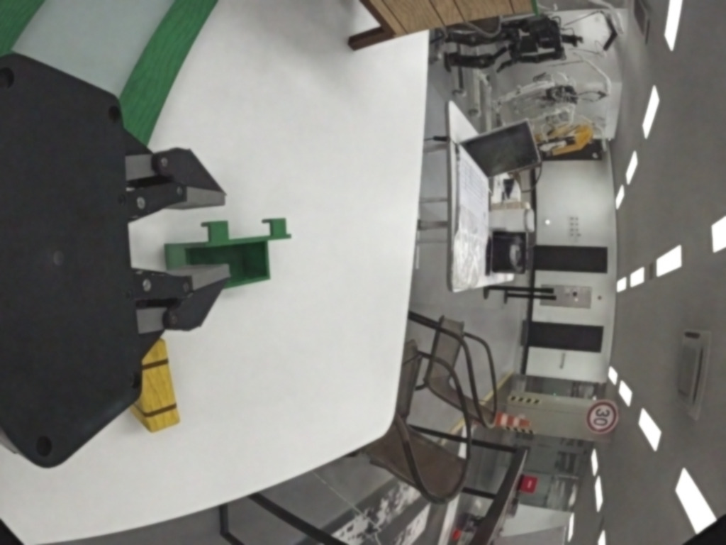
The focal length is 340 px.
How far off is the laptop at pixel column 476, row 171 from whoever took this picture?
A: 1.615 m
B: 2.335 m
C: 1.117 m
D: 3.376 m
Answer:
C
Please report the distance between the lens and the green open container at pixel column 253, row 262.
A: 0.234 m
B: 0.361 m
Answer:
A
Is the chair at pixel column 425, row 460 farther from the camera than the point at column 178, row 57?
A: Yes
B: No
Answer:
A
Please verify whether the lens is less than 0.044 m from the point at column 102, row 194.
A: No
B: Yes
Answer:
A
